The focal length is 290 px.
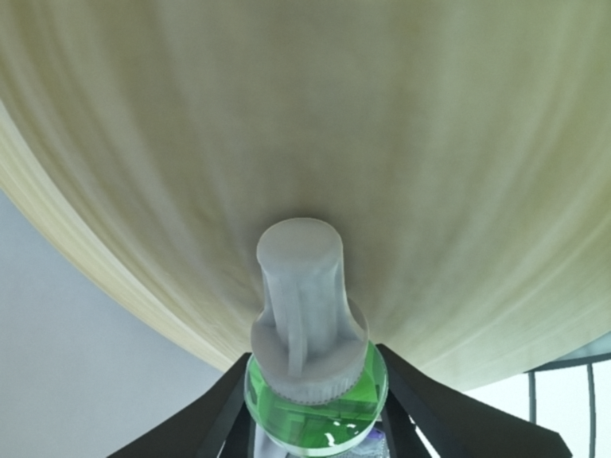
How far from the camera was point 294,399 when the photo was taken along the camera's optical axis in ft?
0.20

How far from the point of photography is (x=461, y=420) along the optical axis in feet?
0.15

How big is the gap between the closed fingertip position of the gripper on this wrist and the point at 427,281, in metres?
0.06

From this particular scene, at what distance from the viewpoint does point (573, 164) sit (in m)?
0.03

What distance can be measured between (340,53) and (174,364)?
0.33 meters

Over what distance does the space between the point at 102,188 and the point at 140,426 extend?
0.851ft

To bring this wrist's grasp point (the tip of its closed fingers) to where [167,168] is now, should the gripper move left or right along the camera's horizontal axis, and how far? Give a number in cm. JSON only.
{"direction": "left", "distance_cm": 3.1}

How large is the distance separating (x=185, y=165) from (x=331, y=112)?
30 mm

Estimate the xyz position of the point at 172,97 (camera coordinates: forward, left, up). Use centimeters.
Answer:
(3.9, 2.1, 2.1)

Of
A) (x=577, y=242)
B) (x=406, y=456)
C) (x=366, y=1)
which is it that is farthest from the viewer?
(x=406, y=456)

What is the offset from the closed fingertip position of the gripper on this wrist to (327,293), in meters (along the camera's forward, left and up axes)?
(-0.052, 0.000, 0.039)

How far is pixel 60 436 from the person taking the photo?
0.11 m

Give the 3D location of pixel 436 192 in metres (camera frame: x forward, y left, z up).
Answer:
(0.045, -0.022, 0.006)

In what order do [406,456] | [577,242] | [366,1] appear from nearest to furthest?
[366,1] < [577,242] < [406,456]

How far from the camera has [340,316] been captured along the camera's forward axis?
0.06 metres

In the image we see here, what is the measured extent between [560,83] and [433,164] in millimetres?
24

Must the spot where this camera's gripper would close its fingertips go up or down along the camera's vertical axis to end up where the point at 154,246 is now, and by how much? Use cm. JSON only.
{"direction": "up", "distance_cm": 4.5}

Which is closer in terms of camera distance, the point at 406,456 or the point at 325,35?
the point at 325,35

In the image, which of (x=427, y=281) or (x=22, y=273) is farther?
(x=22, y=273)

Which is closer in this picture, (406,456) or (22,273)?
(406,456)

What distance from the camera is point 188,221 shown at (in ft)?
0.21

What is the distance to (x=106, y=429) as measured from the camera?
0.501ft

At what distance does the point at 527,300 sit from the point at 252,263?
3.34 inches

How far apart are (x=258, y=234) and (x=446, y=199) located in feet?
0.13

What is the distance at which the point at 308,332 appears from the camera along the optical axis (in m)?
0.06

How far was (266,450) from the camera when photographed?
66.5cm

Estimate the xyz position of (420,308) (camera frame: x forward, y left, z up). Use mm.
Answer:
(83, -36, -25)
